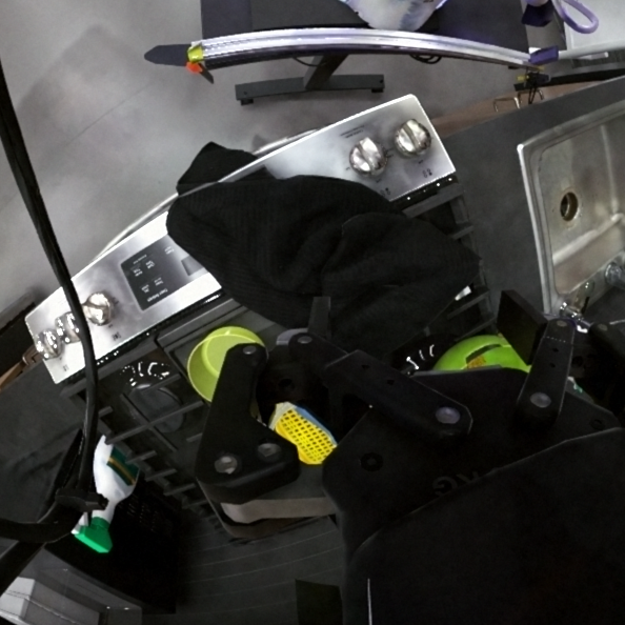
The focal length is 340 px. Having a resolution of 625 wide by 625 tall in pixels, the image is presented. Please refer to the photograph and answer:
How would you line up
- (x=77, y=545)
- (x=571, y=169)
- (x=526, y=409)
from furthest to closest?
(x=571, y=169), (x=77, y=545), (x=526, y=409)

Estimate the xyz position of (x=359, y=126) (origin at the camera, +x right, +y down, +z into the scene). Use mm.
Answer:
(62, -253, 408)

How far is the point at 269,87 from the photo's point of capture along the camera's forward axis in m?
1.05

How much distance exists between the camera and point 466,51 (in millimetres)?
372

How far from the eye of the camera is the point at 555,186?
2.201ft

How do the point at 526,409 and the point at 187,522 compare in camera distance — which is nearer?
the point at 526,409

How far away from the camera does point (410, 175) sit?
421 mm

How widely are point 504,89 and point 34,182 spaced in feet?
5.94

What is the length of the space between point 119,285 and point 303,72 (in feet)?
3.71

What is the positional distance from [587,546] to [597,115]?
880mm

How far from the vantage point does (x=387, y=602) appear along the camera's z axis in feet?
0.11

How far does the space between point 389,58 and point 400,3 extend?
105.8 cm

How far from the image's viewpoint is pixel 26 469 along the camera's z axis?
54.1cm

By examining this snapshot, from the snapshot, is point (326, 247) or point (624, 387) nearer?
point (624, 387)

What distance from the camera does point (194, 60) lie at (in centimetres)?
35.2

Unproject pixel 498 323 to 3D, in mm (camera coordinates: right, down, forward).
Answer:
(93, 7, 152)

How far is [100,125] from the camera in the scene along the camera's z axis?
104.7cm

